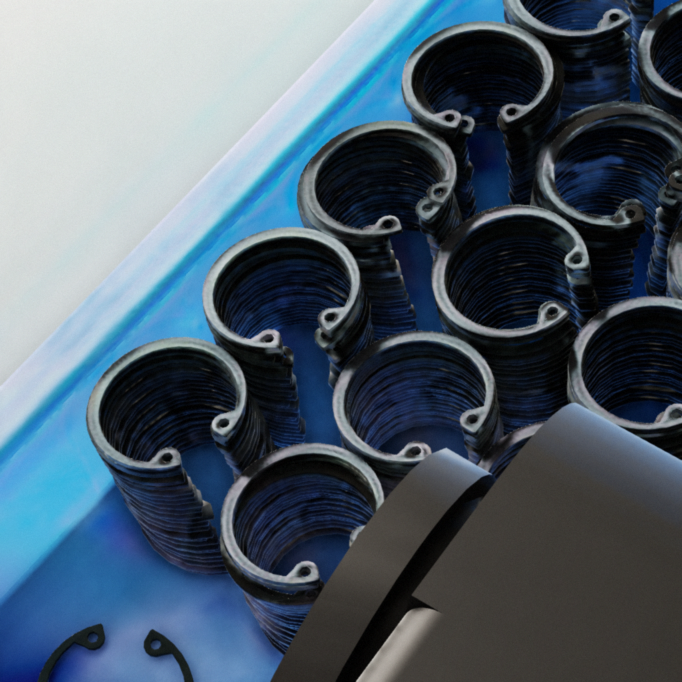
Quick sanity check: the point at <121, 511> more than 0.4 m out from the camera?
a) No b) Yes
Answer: b) Yes
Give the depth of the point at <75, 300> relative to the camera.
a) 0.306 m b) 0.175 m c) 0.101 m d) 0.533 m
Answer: d) 0.533 m
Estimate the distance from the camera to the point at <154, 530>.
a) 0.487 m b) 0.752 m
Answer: a) 0.487 m
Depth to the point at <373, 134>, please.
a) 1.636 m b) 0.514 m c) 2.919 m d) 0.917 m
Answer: b) 0.514 m
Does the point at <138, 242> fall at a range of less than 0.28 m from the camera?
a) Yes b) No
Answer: b) No
